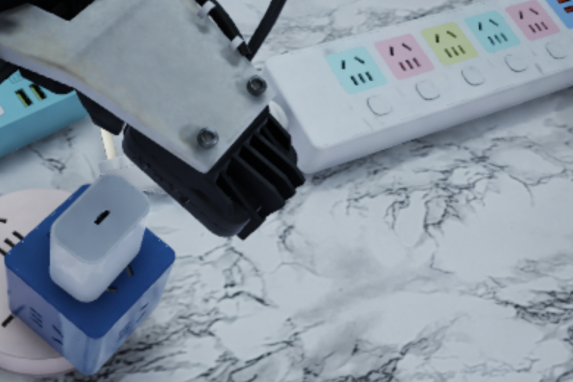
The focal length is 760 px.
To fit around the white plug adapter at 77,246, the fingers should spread 5.7 centimetres.
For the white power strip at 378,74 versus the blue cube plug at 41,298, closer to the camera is the blue cube plug.
